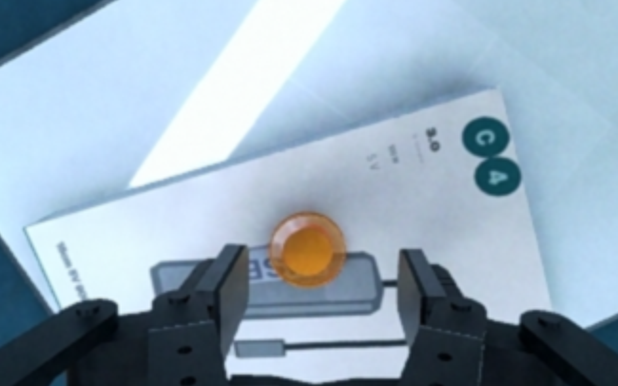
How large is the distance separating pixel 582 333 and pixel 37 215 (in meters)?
0.211

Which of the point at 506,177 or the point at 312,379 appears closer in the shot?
the point at 506,177

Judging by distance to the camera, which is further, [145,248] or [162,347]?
[145,248]

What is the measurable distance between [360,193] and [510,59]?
0.083m

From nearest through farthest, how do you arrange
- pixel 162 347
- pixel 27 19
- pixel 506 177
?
pixel 162 347 → pixel 506 177 → pixel 27 19

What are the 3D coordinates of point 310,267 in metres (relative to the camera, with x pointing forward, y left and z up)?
(0.182, -0.001, -0.028)

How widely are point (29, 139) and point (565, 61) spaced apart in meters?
0.226

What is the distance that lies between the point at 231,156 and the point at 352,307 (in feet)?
0.264

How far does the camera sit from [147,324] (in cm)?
11.3

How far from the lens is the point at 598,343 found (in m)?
0.096

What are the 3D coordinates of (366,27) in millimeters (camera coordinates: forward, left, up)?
(185, -23, 67)

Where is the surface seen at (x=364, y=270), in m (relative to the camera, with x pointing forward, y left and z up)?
(0.187, -0.022, -0.031)

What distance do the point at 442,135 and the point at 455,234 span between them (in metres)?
0.039

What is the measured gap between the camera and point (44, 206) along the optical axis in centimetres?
21.1

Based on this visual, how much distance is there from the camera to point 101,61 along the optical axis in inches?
7.63

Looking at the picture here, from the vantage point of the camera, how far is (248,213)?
0.183m

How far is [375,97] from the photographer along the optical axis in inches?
7.55

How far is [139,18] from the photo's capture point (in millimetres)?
189

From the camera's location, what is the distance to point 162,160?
0.203m

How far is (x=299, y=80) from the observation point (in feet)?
0.628

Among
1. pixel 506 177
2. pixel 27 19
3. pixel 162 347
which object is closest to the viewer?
pixel 162 347

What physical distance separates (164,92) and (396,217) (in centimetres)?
10.8

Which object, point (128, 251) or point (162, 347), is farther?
point (128, 251)
